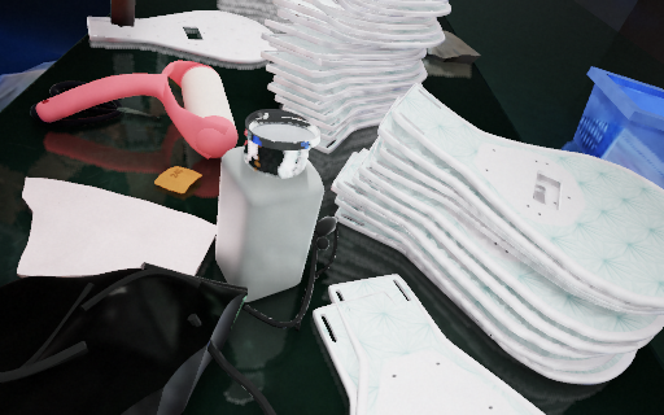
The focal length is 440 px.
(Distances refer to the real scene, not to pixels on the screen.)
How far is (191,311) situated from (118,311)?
35 millimetres

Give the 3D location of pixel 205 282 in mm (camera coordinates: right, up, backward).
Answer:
(-74, -44, -259)

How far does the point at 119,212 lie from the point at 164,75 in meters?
0.156

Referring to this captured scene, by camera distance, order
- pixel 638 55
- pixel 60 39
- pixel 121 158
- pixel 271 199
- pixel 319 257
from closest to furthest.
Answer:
1. pixel 271 199
2. pixel 319 257
3. pixel 121 158
4. pixel 638 55
5. pixel 60 39

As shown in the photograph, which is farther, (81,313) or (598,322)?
(598,322)

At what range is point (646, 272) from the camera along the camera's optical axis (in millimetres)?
302

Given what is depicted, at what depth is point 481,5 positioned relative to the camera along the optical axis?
47.06 inches

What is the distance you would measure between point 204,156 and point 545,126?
52.8cm

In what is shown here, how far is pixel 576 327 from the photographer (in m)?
0.300

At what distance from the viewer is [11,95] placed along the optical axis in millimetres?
1414

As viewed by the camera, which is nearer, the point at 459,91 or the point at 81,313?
the point at 81,313

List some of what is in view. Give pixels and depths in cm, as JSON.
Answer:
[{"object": "grey bottle", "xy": [266, 217], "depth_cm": 27.1}, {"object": "pink lint roller", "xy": [206, 91], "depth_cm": 45.2}, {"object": "black cord", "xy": [323, 223], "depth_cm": 34.4}]

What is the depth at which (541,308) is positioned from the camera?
0.308m

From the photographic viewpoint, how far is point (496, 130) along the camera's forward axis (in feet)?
2.095

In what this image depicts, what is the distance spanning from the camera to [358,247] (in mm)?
398

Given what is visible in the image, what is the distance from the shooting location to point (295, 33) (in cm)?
44.1

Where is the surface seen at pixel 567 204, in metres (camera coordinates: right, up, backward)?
(0.185, 0.003, -0.348)

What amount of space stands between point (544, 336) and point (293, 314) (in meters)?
0.180
